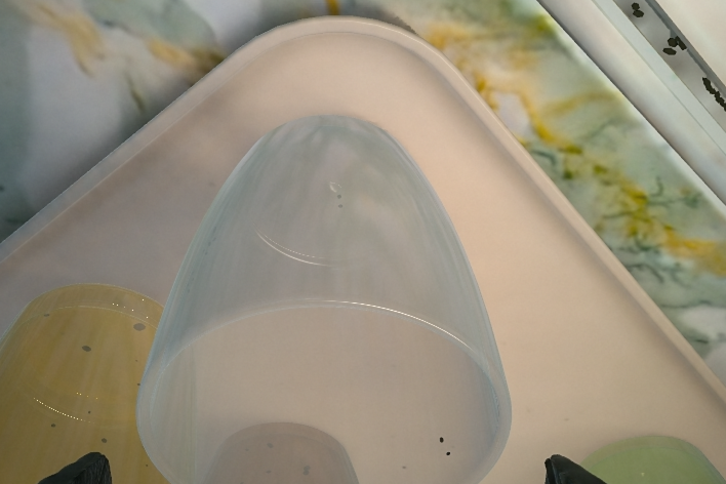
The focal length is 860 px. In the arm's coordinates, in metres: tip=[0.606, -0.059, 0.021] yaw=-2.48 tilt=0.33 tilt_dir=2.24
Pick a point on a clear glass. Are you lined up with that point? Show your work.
Clear glass: pixel (338, 415)
Spot straight below the gripper: (331, 220)
Offset right in the image ≈ 0.002 m
Offset up in the image ≈ -0.024 m
Image right, in the arm's axes = (cos(yaw), sin(yaw)) = (cos(-2.48), sin(-2.48)) = (-0.789, -0.614)
Image up, in the arm's axes = (-sin(yaw), cos(yaw)) = (0.614, -0.789)
Move = offset right · image right + offset up · image up = 0.002 · (-0.789, -0.614) + (-0.024) · (0.614, -0.789) = (-0.016, 0.018) m
New position = tip + move = (0.606, -0.059) + (-0.016, 0.018) = (0.590, -0.041) m
Length of the move = √((-0.016)² + 0.018²) = 0.024 m
Lined up (within 0.02 m)? 0.024 ≥ 0.02, so no
